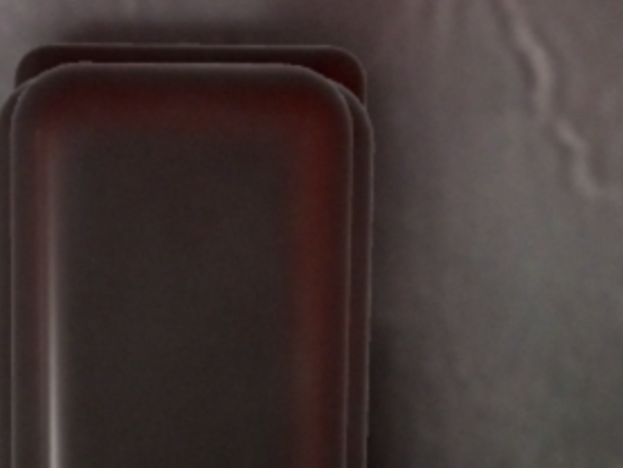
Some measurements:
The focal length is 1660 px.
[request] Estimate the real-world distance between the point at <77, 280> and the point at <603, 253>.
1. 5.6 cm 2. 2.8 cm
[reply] 1. 5.6 cm
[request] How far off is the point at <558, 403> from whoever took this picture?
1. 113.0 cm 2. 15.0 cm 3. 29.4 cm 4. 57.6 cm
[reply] 2. 15.0 cm
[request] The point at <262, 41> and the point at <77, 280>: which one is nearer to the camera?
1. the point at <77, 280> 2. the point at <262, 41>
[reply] 1. the point at <77, 280>
